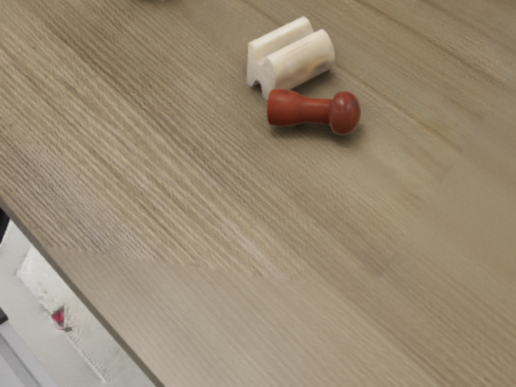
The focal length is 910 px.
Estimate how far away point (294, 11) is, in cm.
67.1
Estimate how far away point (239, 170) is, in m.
0.562
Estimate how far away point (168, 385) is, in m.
0.461
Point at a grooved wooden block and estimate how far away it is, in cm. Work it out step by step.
Position in the image: (274, 65)
Edges: (247, 77), (328, 36)
Apparent span = sqrt((328 - 247)**2 + (77 - 36)**2) = 91 px
True span ~ 6.1 cm
Depth = focal length * true span / apparent span = 910 * 6.1 / 91 = 61.0 cm
